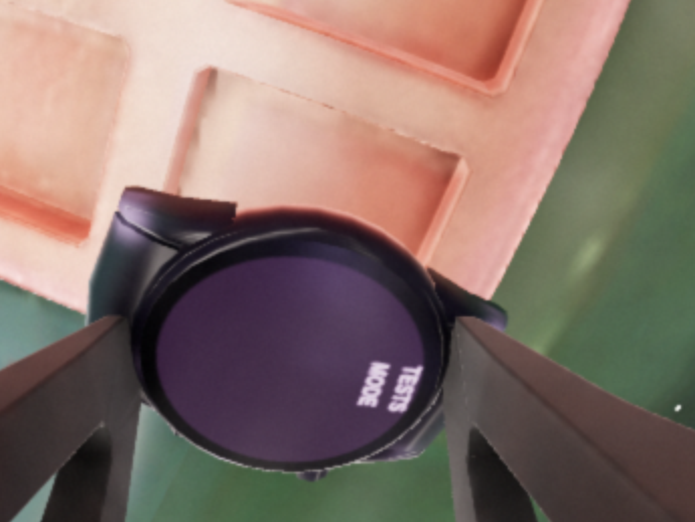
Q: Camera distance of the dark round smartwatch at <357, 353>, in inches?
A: 3.2 inches
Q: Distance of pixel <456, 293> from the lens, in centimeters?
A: 8.5 centimeters
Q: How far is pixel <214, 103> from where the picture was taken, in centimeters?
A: 13.3 centimeters
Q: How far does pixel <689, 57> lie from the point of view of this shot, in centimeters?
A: 14.0 centimeters
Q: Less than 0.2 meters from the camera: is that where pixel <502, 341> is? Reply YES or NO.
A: YES
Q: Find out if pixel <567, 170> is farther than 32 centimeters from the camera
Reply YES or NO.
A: NO
